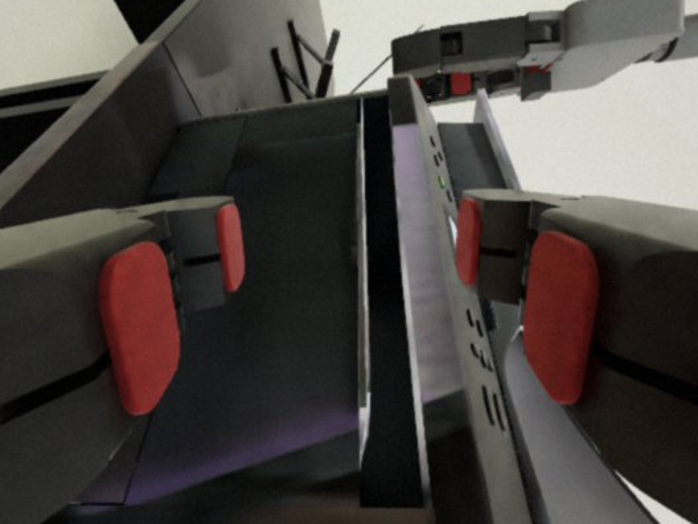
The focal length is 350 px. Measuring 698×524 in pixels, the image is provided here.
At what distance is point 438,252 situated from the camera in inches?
7.86

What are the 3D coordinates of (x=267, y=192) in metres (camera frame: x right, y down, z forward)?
(-0.060, -0.051, 0.257)

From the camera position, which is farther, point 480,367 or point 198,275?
point 480,367

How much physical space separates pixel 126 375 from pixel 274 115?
29.7 centimetres

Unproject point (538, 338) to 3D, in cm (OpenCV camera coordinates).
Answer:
(4.4, 1.8, 8.1)

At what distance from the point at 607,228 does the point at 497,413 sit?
0.500ft

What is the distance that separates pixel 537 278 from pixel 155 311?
0.291ft

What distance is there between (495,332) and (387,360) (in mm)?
244

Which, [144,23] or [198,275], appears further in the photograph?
[144,23]

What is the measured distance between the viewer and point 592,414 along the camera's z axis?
0.208 feet

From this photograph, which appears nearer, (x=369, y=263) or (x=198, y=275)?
(x=198, y=275)

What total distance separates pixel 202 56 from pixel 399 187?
12.66 inches

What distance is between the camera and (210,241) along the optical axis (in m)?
0.13

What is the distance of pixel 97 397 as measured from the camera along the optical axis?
2.38 inches

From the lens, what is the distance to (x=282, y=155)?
280mm

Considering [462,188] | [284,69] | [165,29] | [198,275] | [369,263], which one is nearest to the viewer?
[198,275]

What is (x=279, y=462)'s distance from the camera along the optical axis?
15.2cm

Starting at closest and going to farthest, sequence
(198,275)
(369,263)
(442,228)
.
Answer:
1. (198,275)
2. (442,228)
3. (369,263)

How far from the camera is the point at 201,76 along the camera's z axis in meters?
0.39

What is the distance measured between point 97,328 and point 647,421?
0.09 m

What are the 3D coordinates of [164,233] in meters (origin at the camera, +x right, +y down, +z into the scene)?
(-0.057, -0.009, 0.107)

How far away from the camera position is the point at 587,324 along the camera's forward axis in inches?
2.48

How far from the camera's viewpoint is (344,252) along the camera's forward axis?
21.3cm
